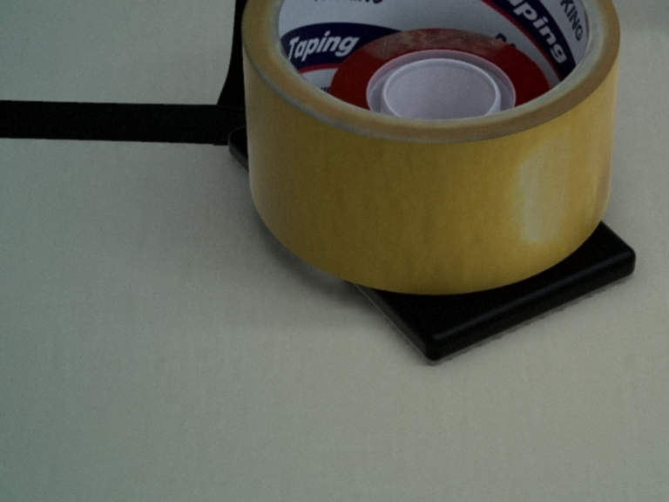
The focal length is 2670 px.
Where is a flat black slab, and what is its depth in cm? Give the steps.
Position in the image: (435, 321)
Edge pixels: (392, 323), (635, 261)
Apparent size = sqrt((635 - 392)**2 + (323 - 261)**2) = 251 px
Physical size ~ 6.3 cm
Distance = focal length * physical size / apparent size = 2670 * 6.3 / 251 = 67.0 cm
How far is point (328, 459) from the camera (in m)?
0.611
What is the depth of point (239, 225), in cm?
67.2
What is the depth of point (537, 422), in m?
0.622
